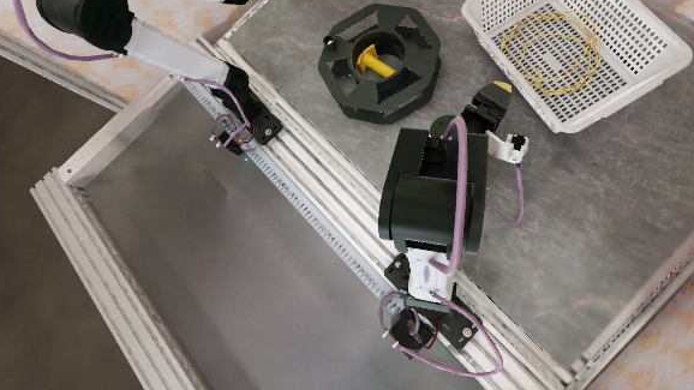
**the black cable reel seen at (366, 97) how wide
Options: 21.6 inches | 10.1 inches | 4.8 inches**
10.1 inches

